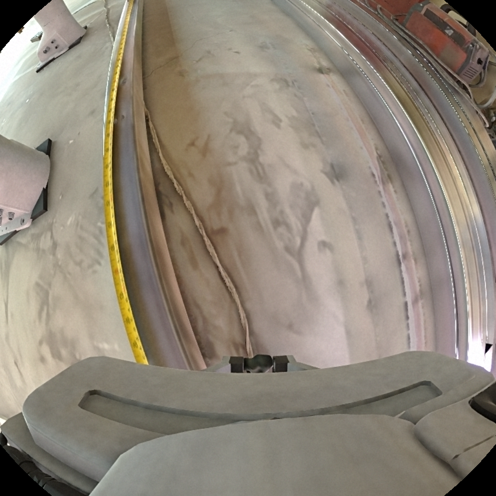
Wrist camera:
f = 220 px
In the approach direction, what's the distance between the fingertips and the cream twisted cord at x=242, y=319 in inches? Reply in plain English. The cream twisted cord at x=242, y=319 is 4.4 inches ahead.
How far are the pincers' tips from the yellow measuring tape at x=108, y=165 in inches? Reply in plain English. 10.3 inches in a straight line.
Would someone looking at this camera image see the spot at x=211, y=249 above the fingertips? Yes.
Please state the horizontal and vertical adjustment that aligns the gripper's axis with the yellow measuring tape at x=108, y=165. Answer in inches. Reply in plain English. The sideways and vertical offset from the gripper's axis to the yellow measuring tape at x=108, y=165 is 6.9 inches to the left and 7.5 inches up.
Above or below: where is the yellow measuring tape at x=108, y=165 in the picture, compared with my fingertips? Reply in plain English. The yellow measuring tape at x=108, y=165 appears above the fingertips in the picture.
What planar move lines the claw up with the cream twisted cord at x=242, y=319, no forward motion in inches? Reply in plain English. The move is 0.6 inches to the left and 0.5 inches up.
